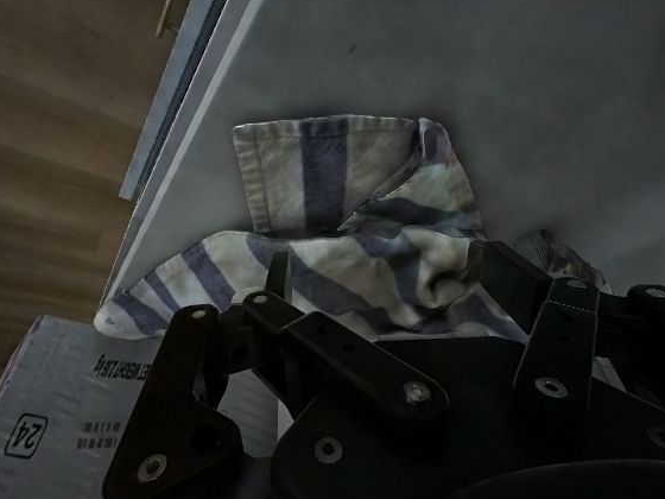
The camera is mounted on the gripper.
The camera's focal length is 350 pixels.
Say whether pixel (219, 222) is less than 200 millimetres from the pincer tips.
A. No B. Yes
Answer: B
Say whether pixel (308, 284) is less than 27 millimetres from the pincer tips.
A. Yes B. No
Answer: B
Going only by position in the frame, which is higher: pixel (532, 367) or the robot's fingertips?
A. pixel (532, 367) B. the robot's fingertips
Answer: B
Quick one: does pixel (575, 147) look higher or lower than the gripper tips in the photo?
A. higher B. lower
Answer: A
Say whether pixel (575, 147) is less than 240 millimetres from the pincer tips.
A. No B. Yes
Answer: B
